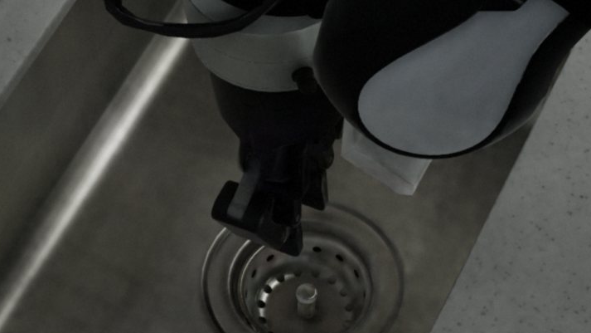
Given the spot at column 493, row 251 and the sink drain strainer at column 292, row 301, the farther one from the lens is the sink drain strainer at column 292, row 301.
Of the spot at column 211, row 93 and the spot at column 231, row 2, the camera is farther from the spot at column 211, row 93.
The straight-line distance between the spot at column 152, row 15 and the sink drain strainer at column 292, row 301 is 207mm.
